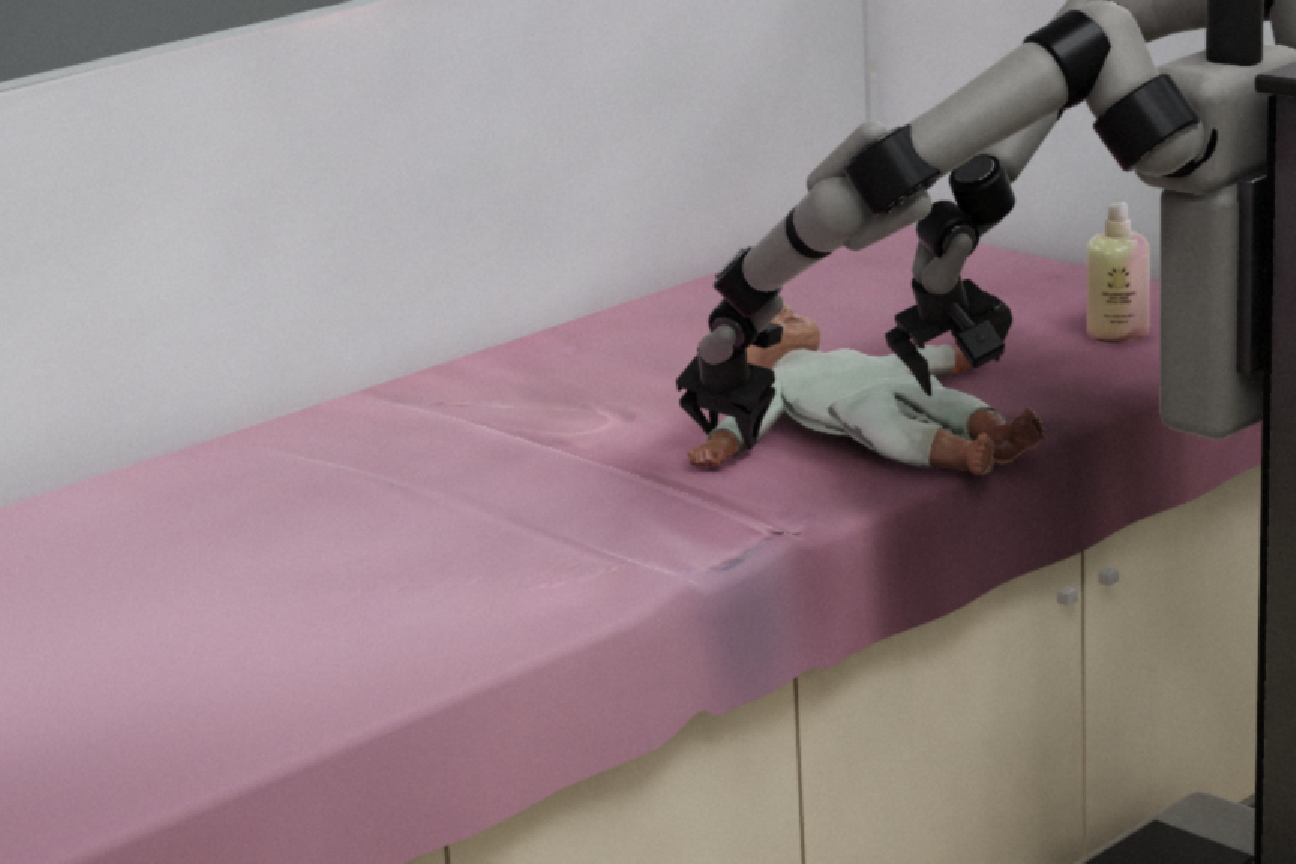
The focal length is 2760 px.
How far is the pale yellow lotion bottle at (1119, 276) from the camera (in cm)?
360.6
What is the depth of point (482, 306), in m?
3.775
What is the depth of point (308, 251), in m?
3.560
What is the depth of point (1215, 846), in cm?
343.4
